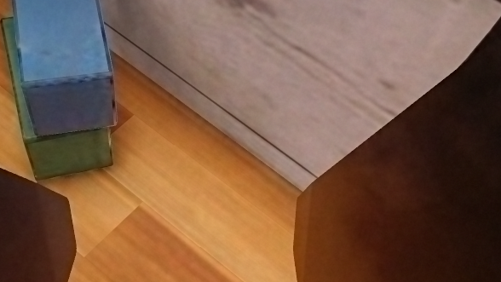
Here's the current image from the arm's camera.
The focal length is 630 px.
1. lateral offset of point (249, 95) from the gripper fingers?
0.6 inches to the right.
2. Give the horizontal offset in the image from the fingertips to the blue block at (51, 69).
1.9 inches to the left.
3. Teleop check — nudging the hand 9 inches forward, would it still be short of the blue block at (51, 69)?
No.
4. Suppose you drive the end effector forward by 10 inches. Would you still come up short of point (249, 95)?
No.
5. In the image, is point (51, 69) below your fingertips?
No.
